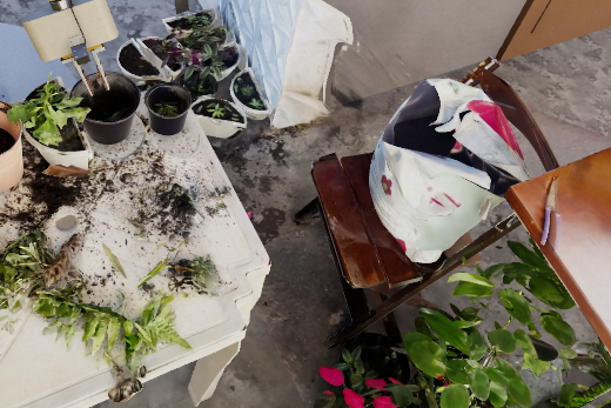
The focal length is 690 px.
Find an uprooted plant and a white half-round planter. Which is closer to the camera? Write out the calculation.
Uprooted plant: pixel (35, 267), depth ≈ 131.3 cm
White half-round planter: pixel (248, 95), depth ≈ 248.5 cm
Compare the depths: 131.3 < 248.5
Answer: uprooted plant
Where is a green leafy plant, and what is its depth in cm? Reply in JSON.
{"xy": [55, 122], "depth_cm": 135.2}
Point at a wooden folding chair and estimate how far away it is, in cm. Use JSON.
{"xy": [344, 211], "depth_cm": 188.4}
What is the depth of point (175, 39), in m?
2.57
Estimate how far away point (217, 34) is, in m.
2.64
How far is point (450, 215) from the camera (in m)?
1.72
